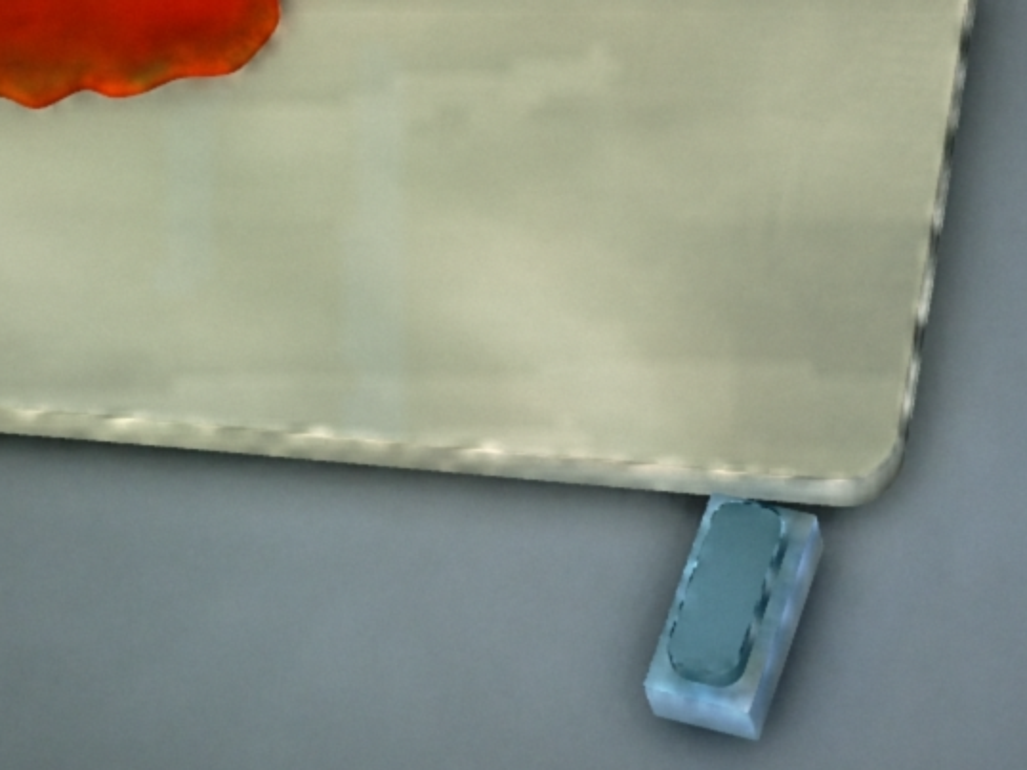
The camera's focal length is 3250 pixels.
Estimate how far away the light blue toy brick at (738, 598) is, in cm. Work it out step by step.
Real span ≈ 3.3 cm
Edges: (696, 725), (770, 504)
Span in pixels = √((770 - 696)² + (725 - 504)²) = 233 px
Distance from the camera = focal length · real span / span in pixels = 3250 · 3.3 / 233 = 46.0 cm
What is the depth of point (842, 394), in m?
0.47
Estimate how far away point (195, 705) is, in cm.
47.7
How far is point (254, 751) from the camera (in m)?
0.47
